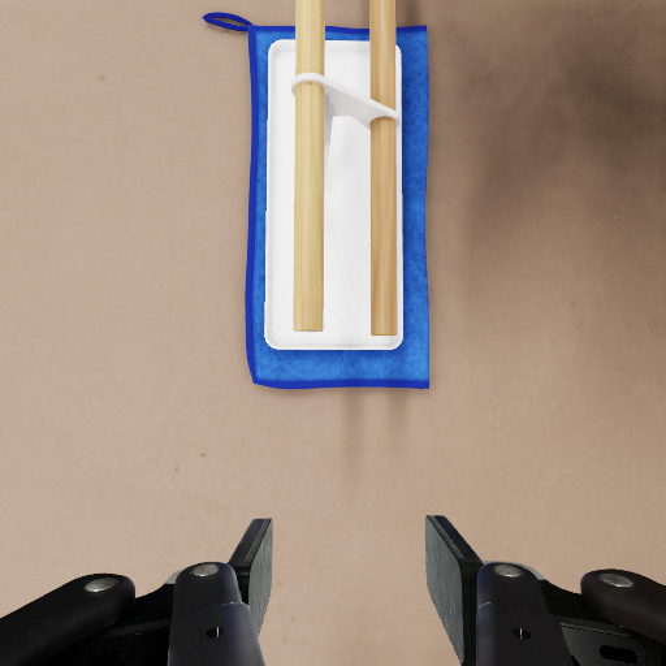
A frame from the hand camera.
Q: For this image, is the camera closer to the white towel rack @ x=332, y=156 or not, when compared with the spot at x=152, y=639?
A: No.
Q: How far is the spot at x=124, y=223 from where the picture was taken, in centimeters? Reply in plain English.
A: The spot at x=124, y=223 is at a depth of 34.4 centimeters.
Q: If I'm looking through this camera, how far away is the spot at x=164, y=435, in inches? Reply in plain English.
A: Relative to the camera, the spot at x=164, y=435 sits at a depth of 13.1 inches.
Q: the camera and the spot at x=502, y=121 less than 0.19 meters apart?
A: No.
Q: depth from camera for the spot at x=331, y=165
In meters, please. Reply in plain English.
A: The spot at x=331, y=165 lies at roughly 0.339 meters from the camera.
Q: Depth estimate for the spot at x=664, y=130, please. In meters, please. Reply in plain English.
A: In camera coordinates, the spot at x=664, y=130 has a depth of 0.354 meters.
